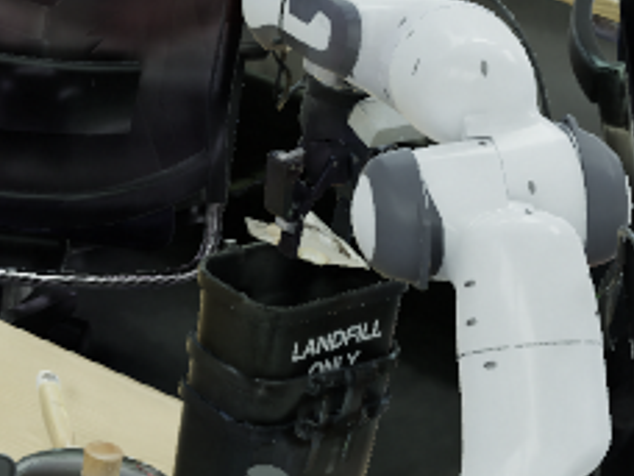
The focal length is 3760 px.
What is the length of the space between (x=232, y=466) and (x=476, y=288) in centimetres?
70.0

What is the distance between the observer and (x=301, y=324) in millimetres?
3419

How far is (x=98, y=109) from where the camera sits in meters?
4.915

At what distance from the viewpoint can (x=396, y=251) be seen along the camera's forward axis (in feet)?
9.481

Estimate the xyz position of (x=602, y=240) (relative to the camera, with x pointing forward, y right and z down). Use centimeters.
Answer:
(292.3, 22.2, 0.2)

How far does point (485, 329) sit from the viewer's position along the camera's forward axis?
110.78 inches

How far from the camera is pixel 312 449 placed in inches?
136.74

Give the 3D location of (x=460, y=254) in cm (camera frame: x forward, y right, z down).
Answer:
(285.9, 10.9, 1.3)

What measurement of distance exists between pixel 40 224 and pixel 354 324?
148.5 cm

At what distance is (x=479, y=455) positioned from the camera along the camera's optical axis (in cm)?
280.8

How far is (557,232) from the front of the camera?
111.39 inches

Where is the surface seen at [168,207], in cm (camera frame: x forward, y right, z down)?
(507.9, -20.1, -4.1)

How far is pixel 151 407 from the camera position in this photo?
12.482ft

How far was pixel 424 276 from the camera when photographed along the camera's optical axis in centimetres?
288.7
